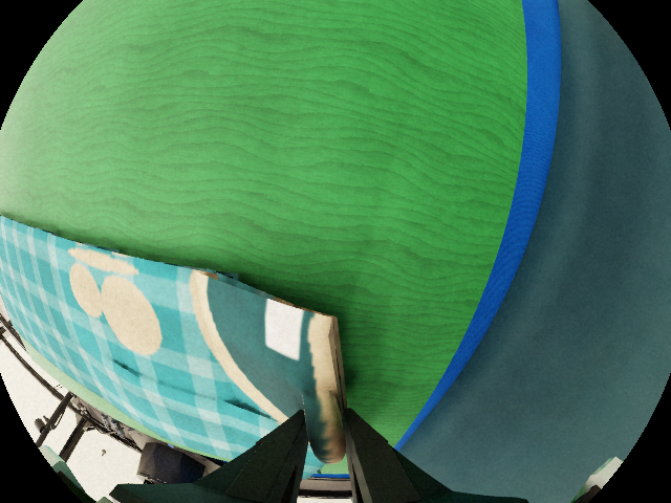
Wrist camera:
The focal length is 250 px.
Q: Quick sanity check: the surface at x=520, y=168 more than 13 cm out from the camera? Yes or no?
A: Yes.
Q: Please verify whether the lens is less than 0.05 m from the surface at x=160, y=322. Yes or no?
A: No.
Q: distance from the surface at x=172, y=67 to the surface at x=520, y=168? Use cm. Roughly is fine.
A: 26 cm.
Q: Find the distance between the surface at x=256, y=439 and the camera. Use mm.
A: 112 mm.
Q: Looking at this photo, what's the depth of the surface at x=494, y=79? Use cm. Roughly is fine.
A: 8 cm.
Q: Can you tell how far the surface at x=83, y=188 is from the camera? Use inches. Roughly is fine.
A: 3 in.
